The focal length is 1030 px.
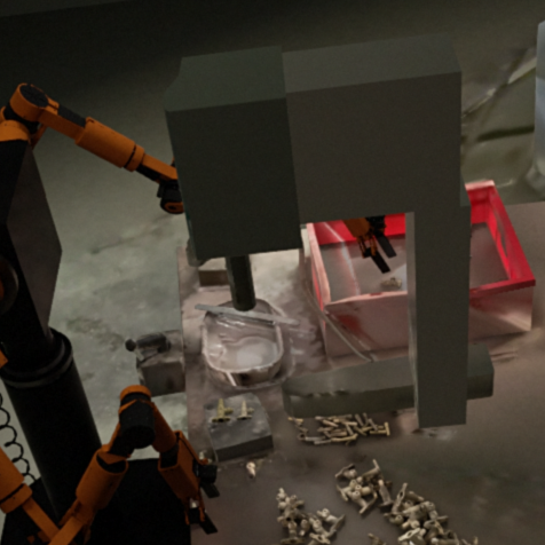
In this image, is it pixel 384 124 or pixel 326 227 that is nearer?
pixel 384 124

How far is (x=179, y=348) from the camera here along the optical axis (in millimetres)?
2410

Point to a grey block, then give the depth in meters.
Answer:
[238,440], 2.145 meters

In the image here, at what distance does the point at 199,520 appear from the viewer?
175.8cm

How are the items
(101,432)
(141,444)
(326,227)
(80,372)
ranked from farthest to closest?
(80,372), (101,432), (326,227), (141,444)

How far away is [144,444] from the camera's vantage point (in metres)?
1.604

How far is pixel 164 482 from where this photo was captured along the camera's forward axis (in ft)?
8.656

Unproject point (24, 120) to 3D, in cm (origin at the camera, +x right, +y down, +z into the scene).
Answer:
(-52.6, -32.1, 220.0)

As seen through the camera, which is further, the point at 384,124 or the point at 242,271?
the point at 242,271

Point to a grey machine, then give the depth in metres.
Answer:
(247, 179), 1.754 metres

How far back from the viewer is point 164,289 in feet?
12.899

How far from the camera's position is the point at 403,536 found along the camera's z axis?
1916 mm

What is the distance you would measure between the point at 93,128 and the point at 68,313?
1758 millimetres

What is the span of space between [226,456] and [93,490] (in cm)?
50.5

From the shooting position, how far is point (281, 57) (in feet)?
5.806

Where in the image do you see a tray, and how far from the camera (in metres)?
[249, 356], 2.338 metres

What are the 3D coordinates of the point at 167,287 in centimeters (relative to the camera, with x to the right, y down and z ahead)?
(-40.0, 5.9, 393.5)

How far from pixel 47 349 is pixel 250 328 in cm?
51.0

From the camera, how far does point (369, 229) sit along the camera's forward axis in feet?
7.802

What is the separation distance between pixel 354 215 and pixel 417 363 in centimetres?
38.9
